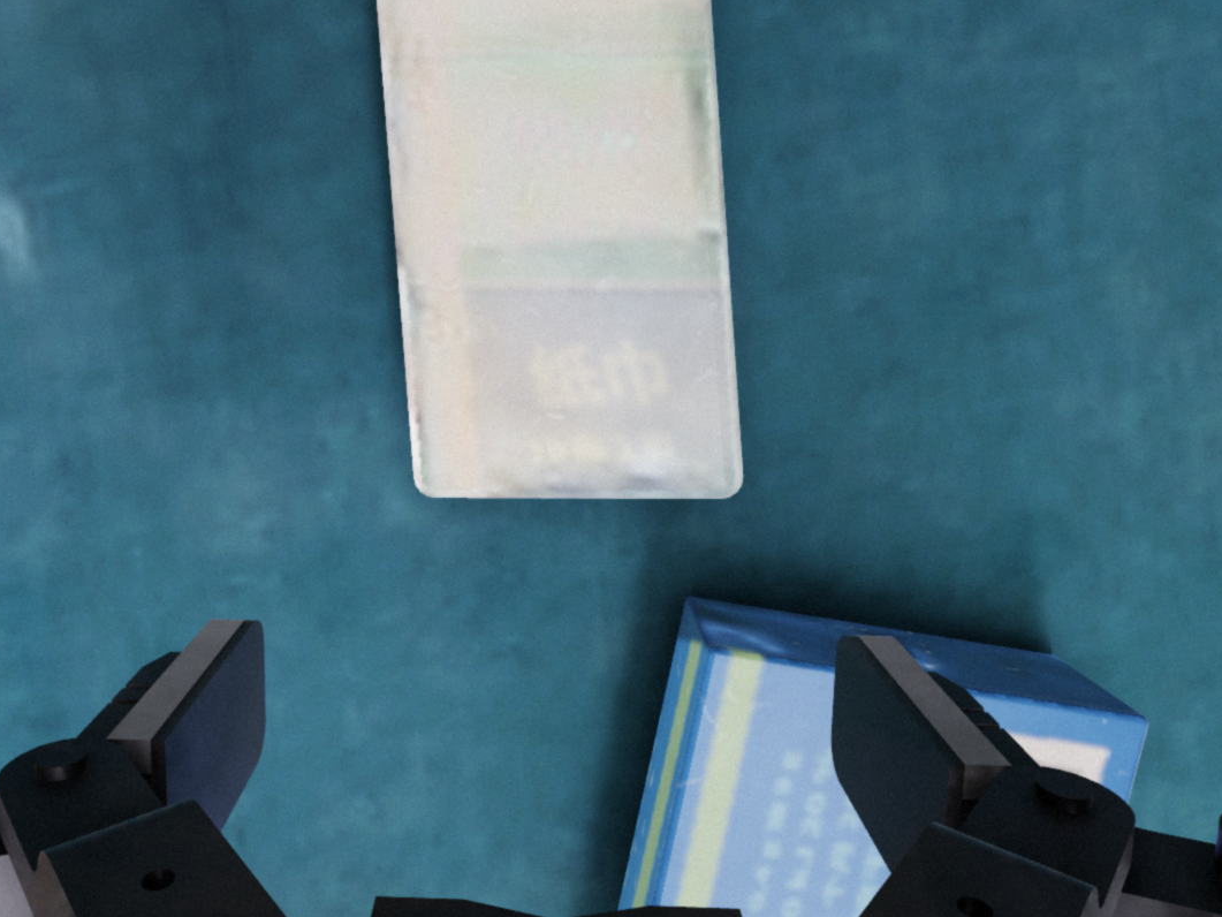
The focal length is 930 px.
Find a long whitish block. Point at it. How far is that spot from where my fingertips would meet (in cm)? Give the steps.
Where the fingertips would meet: pixel (546, 670), depth ≈ 14.5 cm
Long whitish block: pixel (492, 190), depth ≈ 21.5 cm
Forward = object depth - fingertip depth = 21.5 - 14.5 = 7.0 cm
Right of the fingertips ≈ -0.9 cm
Down from the fingertips ≈ -8.8 cm
Straight-line distance = √(forward² + right² + down²) = √(7.0² + (-0.9)² + (-8.8)²) = 11.3 cm
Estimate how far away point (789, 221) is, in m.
0.25
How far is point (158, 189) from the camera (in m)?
0.26
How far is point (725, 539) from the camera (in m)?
0.26
